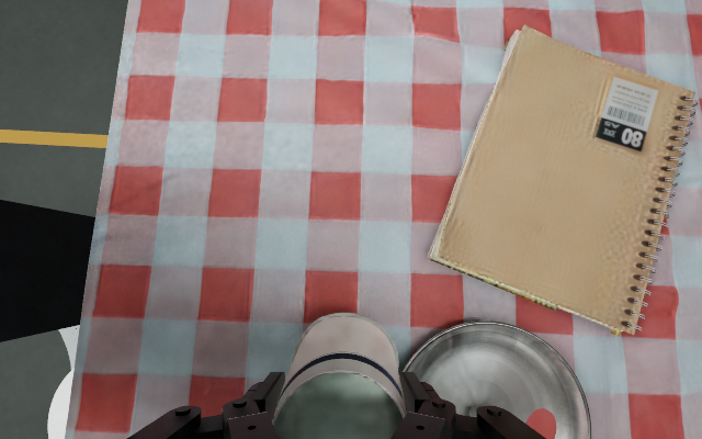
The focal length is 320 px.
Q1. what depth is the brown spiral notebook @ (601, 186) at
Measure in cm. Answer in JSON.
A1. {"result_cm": 24.5}

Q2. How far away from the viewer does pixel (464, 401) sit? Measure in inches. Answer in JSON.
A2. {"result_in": 9.2}

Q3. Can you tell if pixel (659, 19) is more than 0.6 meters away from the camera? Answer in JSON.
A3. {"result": false}

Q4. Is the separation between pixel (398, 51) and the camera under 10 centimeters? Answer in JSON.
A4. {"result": false}

